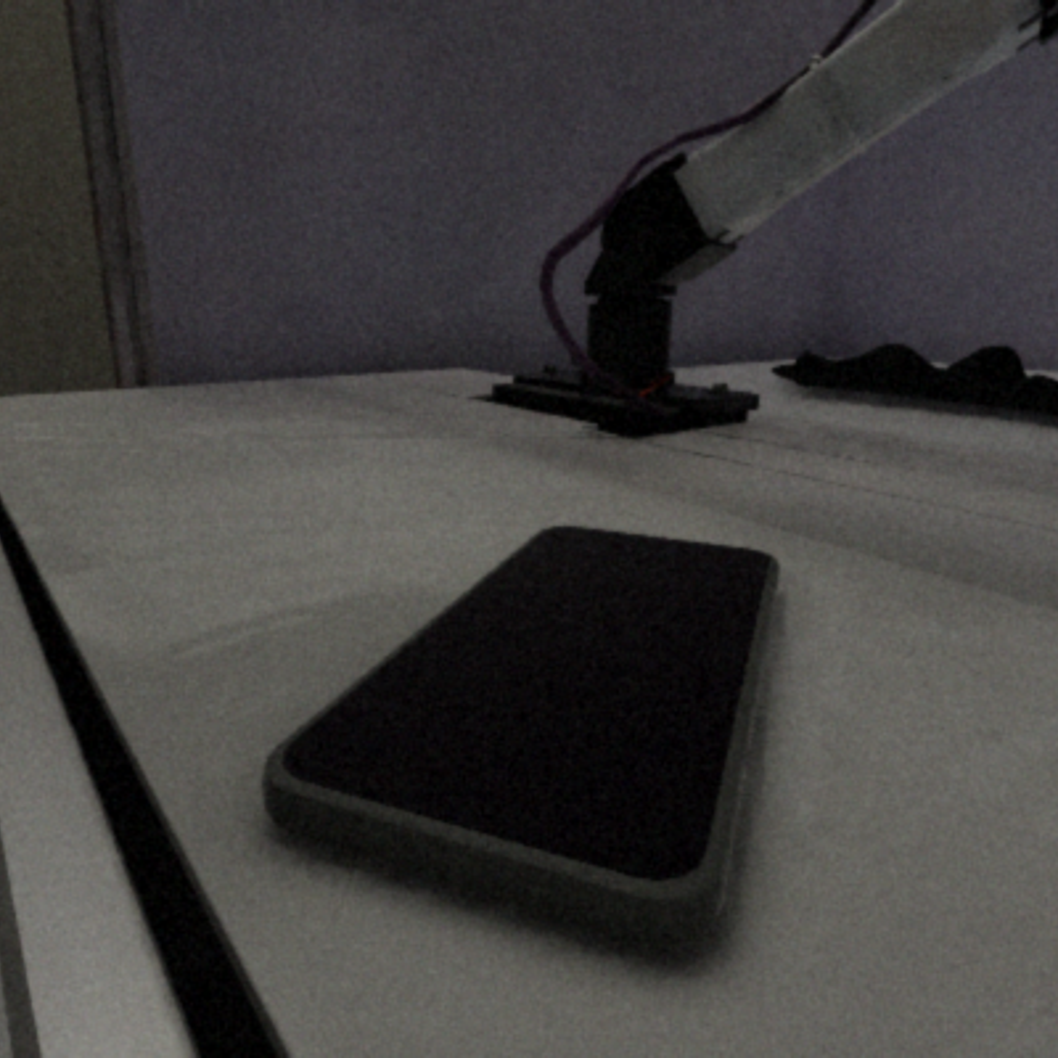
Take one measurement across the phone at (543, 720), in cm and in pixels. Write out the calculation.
Physical size ≈ 7.3 cm
Endpoints: (349, 687), (748, 756)
Apparent size = √((748 - 349)² + (756 - 687)²) = 405 px
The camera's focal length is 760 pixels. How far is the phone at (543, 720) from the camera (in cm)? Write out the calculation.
Distance = focal length × physical size / apparent size = 760 × 7.3 / 405 = 13.7 cm
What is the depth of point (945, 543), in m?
0.268
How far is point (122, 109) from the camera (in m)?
0.597
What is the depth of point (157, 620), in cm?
19.8
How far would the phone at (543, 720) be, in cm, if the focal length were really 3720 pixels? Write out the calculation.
Distance = focal length × physical size / apparent size = 3720 × 7.3 / 405 = 67.1 cm
